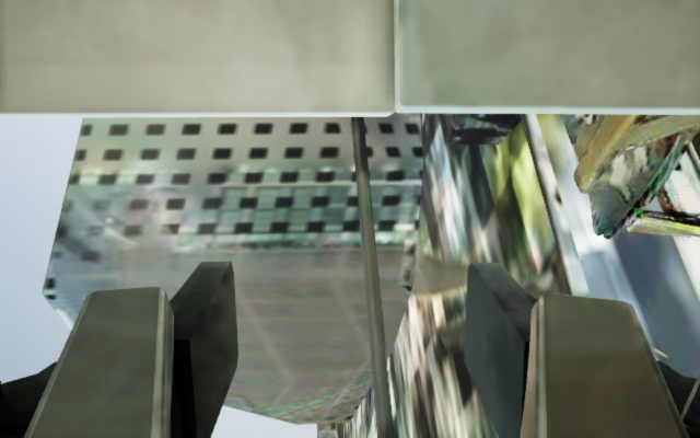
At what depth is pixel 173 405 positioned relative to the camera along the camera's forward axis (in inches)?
3.34

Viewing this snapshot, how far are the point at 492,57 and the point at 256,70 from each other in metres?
0.06

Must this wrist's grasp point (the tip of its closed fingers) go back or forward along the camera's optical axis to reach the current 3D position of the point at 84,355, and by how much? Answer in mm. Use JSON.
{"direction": "back", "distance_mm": 70}

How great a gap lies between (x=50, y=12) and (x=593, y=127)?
1.39m

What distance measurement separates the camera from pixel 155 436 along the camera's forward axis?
0.04 metres

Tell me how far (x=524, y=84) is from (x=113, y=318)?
0.349 ft

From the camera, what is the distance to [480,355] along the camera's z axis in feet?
0.37

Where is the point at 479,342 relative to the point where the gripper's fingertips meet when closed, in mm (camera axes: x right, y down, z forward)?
(23, 5, -13)

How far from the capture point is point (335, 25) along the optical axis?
5.81 inches

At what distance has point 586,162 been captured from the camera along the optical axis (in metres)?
1.12

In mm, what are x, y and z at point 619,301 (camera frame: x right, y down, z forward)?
(31, 10, 72)

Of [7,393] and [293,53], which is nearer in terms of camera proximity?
[7,393]

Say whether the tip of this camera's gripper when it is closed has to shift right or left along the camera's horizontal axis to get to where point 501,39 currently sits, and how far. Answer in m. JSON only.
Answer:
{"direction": "right", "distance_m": 0.033}

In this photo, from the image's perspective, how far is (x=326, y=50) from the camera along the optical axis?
0.15 m

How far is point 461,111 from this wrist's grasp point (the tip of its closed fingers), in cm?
5.2

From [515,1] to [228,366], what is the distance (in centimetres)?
10.0

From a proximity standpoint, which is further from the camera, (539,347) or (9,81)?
(9,81)

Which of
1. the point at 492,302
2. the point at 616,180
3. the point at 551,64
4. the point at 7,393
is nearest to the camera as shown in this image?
the point at 7,393

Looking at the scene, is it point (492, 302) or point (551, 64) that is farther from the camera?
point (551, 64)

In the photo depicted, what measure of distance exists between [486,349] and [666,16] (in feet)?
0.30

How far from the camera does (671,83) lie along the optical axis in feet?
0.47

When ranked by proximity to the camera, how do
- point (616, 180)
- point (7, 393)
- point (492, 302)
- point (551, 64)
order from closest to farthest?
point (7, 393), point (492, 302), point (551, 64), point (616, 180)

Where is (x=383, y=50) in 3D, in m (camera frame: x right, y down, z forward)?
(0.008, -0.040, 0.149)

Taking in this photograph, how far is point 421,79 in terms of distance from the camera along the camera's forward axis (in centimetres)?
13.8

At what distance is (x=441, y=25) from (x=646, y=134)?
1006 millimetres

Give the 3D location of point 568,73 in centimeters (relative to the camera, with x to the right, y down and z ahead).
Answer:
(5.0, -3.3, 14.1)

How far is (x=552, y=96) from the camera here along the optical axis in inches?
5.55
